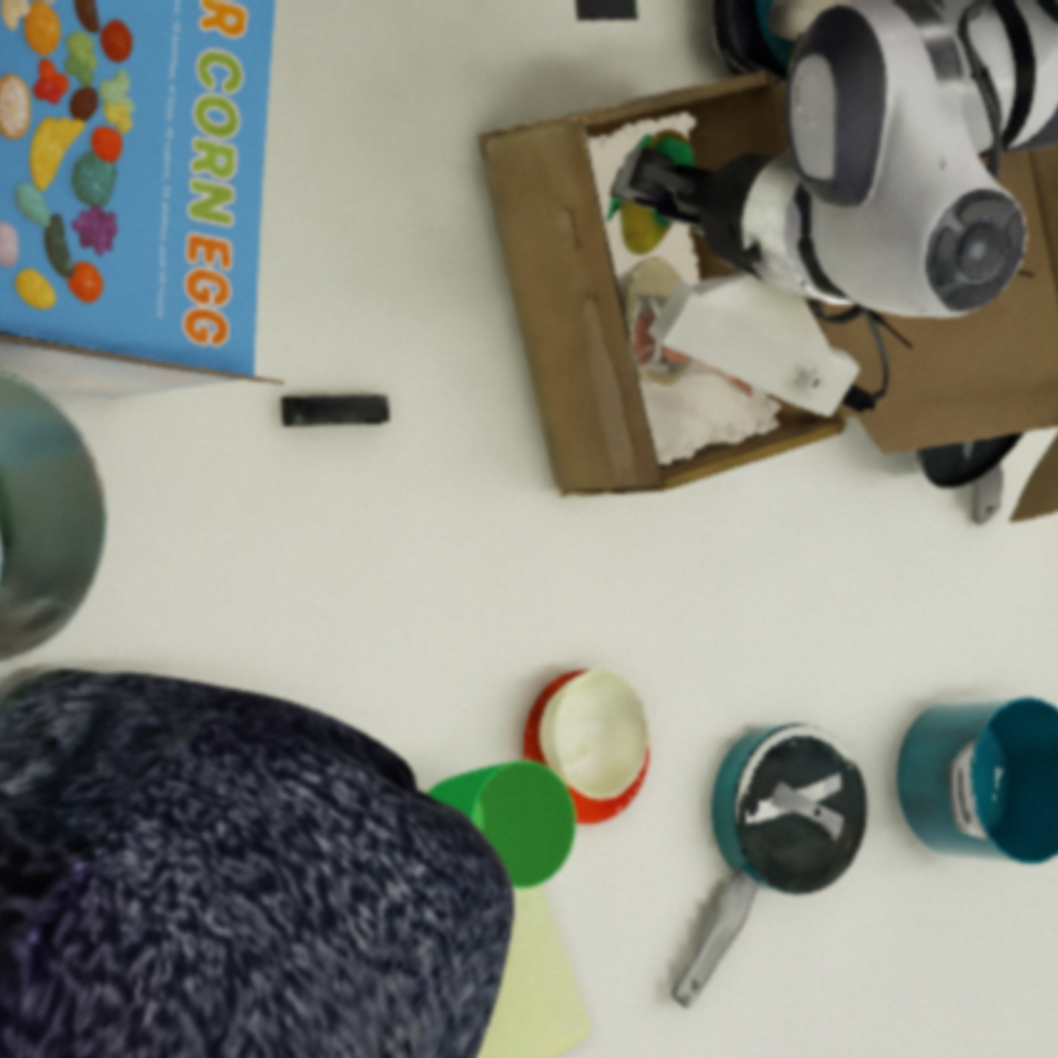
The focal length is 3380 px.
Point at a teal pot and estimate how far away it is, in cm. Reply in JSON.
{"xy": [994, 774], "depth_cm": 238.5}
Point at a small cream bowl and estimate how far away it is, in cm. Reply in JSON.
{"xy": [597, 712], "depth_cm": 217.4}
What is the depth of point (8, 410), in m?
1.88
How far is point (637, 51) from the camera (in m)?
2.22
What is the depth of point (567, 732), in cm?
216.3
